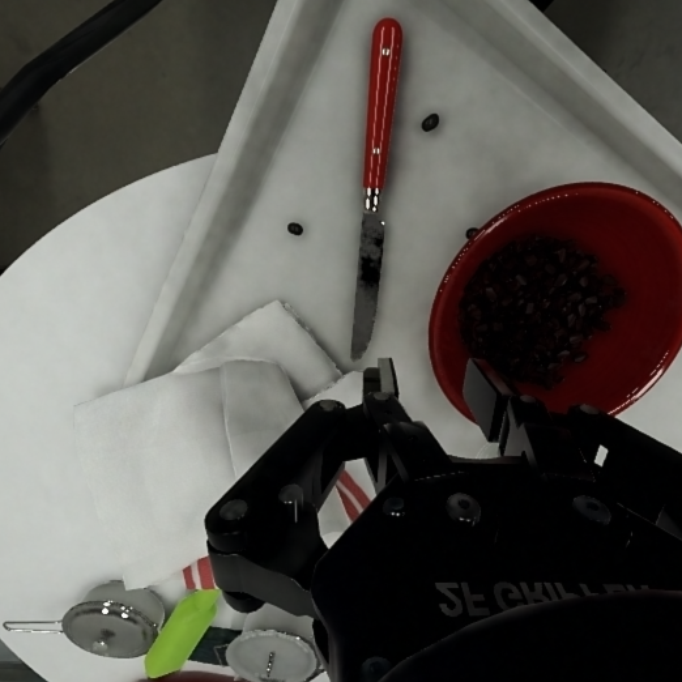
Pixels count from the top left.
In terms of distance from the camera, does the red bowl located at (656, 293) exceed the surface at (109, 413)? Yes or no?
No.
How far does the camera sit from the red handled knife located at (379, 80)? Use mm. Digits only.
215
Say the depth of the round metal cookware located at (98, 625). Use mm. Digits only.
374
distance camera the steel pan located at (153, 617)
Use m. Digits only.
0.387
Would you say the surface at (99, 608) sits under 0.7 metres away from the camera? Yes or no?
Yes.
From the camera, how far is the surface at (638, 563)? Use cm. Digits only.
6.4
